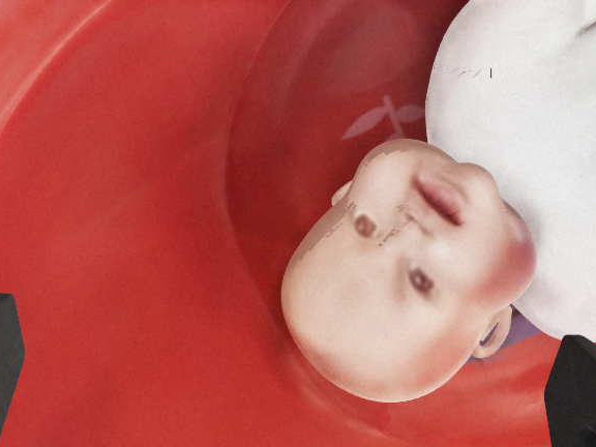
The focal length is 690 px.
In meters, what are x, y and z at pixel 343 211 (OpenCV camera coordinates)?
(0.023, -0.006, 0.352)

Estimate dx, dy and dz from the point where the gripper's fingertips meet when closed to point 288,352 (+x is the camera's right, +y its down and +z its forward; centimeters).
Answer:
(-0.4, 5.9, 30.6)

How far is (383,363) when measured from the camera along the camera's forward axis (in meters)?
0.34

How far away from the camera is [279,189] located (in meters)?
0.40

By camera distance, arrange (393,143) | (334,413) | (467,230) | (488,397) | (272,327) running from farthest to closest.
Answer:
(488,397)
(334,413)
(272,327)
(393,143)
(467,230)

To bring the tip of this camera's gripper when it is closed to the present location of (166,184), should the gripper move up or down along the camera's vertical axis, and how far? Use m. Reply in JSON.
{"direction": "up", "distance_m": 0.038}

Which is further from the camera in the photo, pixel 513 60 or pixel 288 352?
pixel 288 352

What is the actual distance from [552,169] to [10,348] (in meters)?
0.28

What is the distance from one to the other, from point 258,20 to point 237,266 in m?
0.14

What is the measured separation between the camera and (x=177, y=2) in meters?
0.23

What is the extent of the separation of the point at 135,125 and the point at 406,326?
155 mm

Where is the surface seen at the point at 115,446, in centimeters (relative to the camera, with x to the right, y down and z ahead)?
(-8.0, 9.8, 30.3)

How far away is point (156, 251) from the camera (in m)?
0.33

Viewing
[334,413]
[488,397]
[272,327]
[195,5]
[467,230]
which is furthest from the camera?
[488,397]

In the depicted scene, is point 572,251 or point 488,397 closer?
point 572,251

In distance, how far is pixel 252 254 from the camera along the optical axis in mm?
399

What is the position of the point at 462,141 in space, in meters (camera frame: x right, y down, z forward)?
(0.080, -0.040, 0.341)

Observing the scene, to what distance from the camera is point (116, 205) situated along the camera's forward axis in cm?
28.8

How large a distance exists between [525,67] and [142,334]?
222mm

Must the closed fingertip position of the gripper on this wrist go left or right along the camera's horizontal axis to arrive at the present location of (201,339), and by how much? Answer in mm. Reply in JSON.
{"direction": "left", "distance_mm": 48}

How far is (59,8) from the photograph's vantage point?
0.499 ft

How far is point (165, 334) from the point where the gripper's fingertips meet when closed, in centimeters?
23.2

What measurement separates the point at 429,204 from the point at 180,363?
5.73 inches

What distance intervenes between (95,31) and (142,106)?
77 mm

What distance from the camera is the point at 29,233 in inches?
9.21

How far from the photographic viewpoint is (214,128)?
34.1 cm

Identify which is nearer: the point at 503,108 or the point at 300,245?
the point at 503,108
